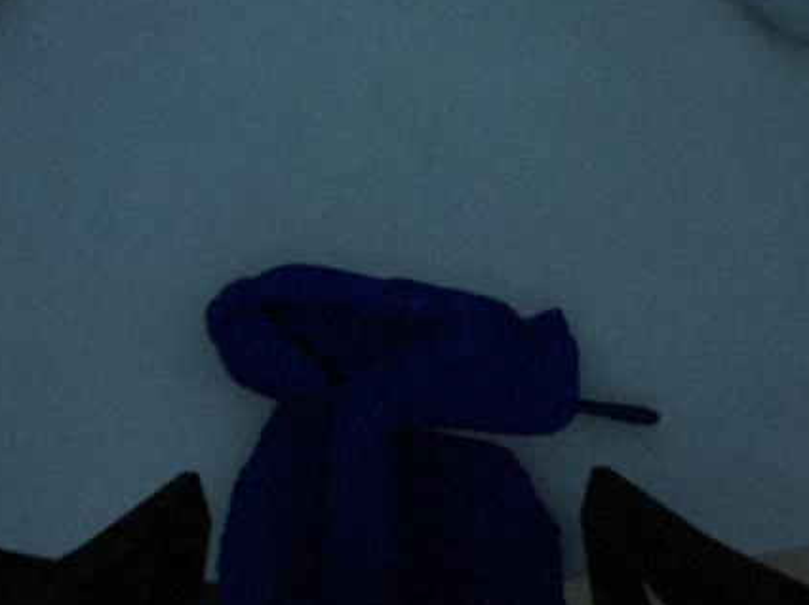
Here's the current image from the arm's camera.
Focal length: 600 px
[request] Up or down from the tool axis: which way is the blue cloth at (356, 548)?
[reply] Down.
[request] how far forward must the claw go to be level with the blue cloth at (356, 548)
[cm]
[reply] 1.8 cm.
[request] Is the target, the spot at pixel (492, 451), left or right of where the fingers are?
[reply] Right.
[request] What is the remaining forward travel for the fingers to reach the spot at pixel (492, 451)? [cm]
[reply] 6.1 cm.
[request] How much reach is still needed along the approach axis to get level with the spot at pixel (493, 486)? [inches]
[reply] 2.1 in.
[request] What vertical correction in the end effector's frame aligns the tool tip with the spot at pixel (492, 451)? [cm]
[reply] Down 4.2 cm.
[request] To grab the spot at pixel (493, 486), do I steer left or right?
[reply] Right.
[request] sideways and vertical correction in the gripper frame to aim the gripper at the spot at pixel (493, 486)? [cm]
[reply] Right 3.1 cm; down 4.8 cm.
